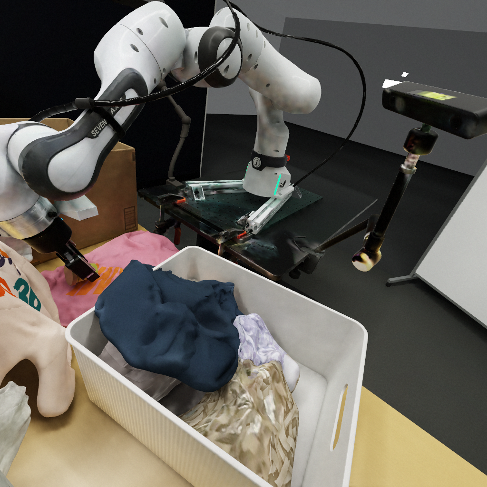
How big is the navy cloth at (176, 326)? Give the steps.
True span ≈ 22.4 cm
Edge pixels: (94, 307), (240, 342)
Span in the image = sqrt((240 - 94)^2 + (342 - 307)^2) = 150 px
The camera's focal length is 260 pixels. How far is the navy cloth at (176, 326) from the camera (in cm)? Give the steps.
Distance from the camera = focal length * true span / span in the image = 260 * 22.4 / 150 = 38.8 cm
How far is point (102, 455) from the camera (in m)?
0.381
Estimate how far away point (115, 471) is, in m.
0.370
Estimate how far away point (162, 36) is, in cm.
48.5
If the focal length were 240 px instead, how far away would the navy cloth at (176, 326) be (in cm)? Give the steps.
Distance from the camera = focal length * true span / span in the image = 240 * 22.4 / 150 = 35.8 cm
